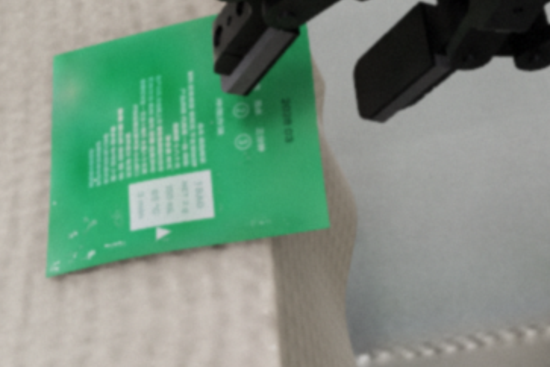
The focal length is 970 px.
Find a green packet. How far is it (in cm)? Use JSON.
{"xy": [200, 164], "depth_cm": 30.6}
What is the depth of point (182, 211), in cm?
30.2
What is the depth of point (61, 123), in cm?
33.8
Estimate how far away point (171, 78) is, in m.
0.33
